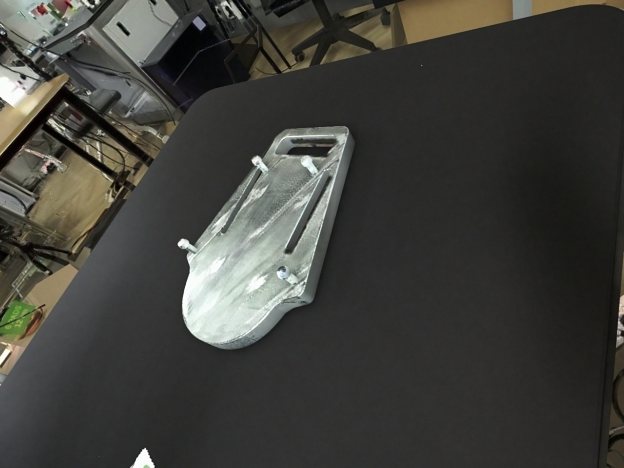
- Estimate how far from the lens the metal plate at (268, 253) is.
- approx. 35.2cm
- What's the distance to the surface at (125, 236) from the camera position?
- approx. 56.6cm
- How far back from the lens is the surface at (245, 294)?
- approx. 33.9cm
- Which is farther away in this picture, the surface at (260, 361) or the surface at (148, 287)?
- the surface at (148, 287)
